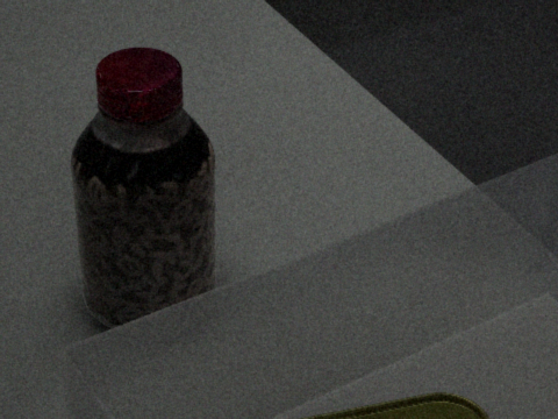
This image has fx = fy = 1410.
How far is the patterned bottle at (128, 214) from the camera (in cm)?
64.0
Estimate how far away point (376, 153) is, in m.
0.809
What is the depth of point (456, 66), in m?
2.340
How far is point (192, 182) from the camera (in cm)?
62.9
